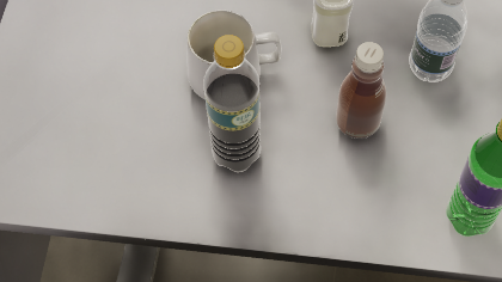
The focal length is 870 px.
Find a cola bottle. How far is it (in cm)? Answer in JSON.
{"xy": [233, 97], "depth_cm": 91.5}
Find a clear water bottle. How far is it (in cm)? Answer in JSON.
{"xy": [429, 63], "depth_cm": 111.9}
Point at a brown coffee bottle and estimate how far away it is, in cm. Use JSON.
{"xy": [368, 79], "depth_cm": 99.5}
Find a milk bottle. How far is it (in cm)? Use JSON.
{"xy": [340, 6], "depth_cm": 109.0}
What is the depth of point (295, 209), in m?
1.053
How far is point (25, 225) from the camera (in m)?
1.014
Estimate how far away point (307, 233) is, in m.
1.038
